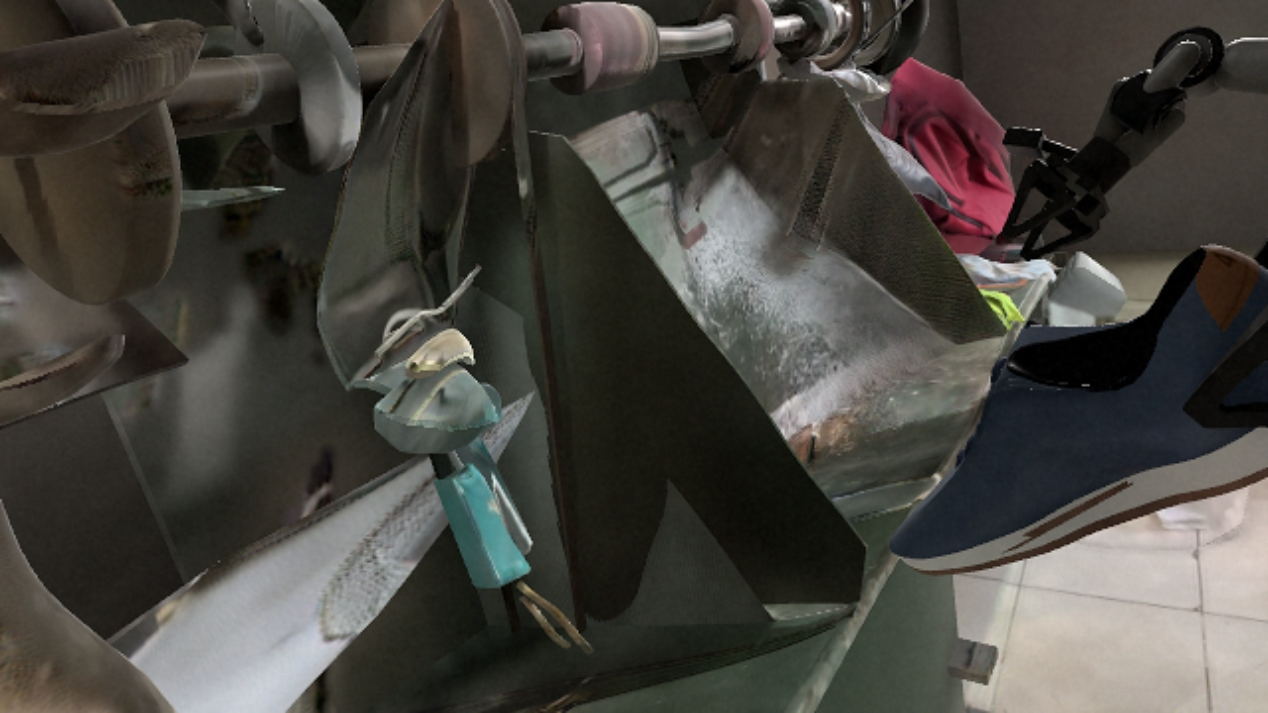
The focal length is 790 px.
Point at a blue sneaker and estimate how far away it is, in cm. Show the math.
Pixel: (1070, 462)
Edges: (1050, 325), (1116, 524)
Size in pixels = √((1116 − 1050)² + (524 − 325)²) = 210 px
True size ≈ 11.5 cm
Distance from the camera = focal length × true size ÷ size in pixels = 790 × 11.5 ÷ 210 = 43.3 cm
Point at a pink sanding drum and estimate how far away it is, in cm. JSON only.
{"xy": [627, 54], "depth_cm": 69.3}
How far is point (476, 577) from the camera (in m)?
0.53
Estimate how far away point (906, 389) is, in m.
1.00
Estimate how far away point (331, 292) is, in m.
0.51
